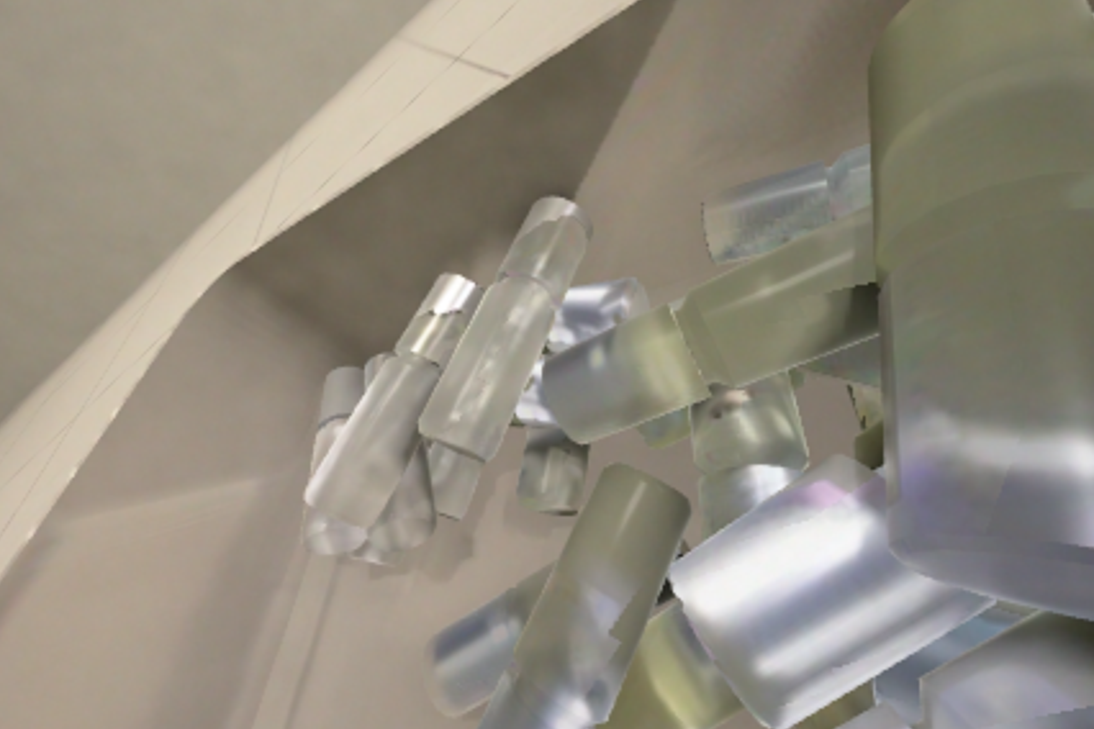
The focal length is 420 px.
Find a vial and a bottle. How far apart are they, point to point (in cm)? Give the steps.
Vial: at (468, 404), depth ~ 9.2 cm
Bottle: at (643, 522), depth ~ 7.8 cm
Difference in the image plane ~ 4.0 cm
Depth difference = 9.2 - 7.8 = 1.4 cm
Straight-line distance = sqrt(difference in the image plane**2 + depth difference**2) = sqrt(4.0**2 + 1.4**2) = 4.2 cm
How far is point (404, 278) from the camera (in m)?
0.162
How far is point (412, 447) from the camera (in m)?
0.112
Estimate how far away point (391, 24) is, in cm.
114.1
